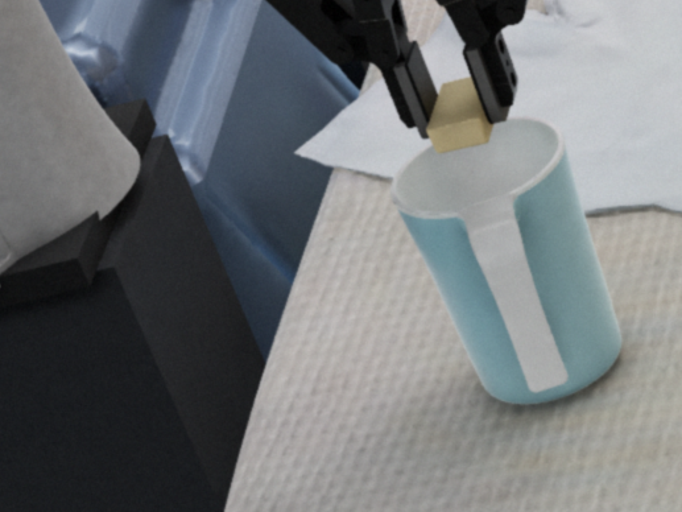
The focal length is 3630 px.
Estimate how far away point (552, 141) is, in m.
1.573
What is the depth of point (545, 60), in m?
1.873
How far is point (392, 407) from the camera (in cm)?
162.3
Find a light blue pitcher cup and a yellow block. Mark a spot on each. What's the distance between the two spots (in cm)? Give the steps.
Light blue pitcher cup: pixel (503, 243), depth ≈ 150.2 cm
Yellow block: pixel (461, 111), depth ≈ 153.2 cm
Gap in the image plane ≈ 5.8 cm
Depth gap = 153.2 − 150.2 = 3.0 cm
Total distance = √(gap in the image plane² + depth gap²) = √(5.8² + 3.0²) = 6.5 cm
